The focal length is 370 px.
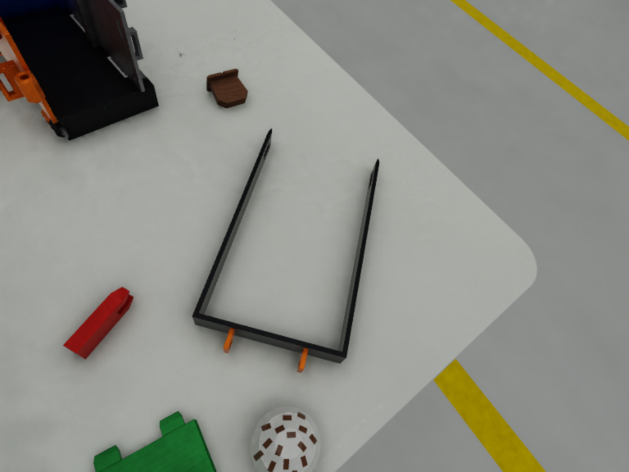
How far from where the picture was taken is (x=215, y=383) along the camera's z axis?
0.292m

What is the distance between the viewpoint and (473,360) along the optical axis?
1.031 meters

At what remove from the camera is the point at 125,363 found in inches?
11.37

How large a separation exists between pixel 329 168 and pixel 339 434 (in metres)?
0.266

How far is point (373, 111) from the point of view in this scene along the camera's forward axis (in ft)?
1.589

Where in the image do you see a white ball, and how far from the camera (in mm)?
(294, 437), 246 mm

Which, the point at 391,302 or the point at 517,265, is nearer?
the point at 391,302

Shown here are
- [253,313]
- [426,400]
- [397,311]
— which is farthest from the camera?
[426,400]

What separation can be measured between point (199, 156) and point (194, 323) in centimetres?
18.4

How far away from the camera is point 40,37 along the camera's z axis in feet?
1.346

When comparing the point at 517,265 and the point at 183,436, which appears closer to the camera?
the point at 183,436

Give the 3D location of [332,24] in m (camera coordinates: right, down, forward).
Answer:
(0.086, -0.993, 1.753)

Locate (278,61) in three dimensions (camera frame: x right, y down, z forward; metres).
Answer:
(-0.049, -0.235, 0.504)

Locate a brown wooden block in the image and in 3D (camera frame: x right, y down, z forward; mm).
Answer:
(227,97), at (-102, -161, 437)

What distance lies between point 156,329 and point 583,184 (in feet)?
5.535

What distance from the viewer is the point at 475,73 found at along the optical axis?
68.49 inches

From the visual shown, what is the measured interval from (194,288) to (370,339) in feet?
0.530

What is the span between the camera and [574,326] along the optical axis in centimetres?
113.9

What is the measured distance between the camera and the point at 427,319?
0.348 meters
